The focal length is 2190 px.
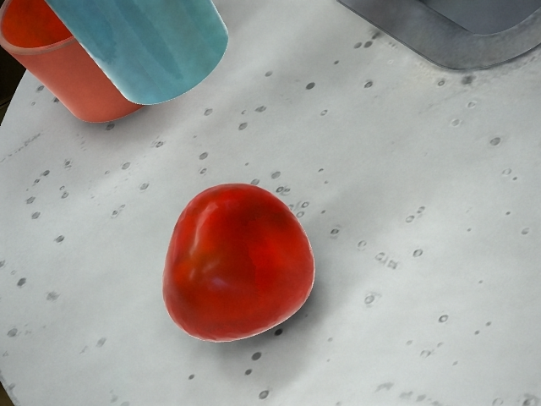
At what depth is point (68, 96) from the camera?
0.737 metres

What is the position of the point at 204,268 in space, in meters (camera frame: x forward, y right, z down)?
(0.598, -0.018, 0.018)

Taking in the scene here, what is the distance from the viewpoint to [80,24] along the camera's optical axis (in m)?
0.643

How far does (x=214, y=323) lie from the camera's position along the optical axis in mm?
606

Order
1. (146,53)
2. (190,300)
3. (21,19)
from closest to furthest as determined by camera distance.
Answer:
1. (190,300)
2. (146,53)
3. (21,19)

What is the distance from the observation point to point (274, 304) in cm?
60.5

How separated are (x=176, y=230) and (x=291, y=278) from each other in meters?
0.035

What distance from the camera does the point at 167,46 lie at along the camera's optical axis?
25.54 inches

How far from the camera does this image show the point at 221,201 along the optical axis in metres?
0.610

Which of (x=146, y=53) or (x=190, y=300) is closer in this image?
(x=190, y=300)

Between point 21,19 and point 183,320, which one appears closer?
point 183,320

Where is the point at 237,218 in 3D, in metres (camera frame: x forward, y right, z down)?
(0.607, -0.009, 0.004)

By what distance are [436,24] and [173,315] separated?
142 mm

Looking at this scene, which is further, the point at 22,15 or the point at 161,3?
the point at 22,15

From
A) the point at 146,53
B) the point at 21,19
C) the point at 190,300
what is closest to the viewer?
the point at 190,300

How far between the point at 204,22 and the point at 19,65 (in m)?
0.857

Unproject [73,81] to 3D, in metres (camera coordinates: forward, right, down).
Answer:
(0.727, -0.066, -0.040)

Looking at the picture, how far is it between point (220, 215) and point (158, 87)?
6.7 cm

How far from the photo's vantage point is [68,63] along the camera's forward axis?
0.720 metres

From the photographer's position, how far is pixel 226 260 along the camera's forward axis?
60.0 centimetres

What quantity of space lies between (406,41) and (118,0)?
0.107 metres

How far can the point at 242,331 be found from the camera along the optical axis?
608 millimetres

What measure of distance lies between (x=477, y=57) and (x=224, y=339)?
0.127 metres
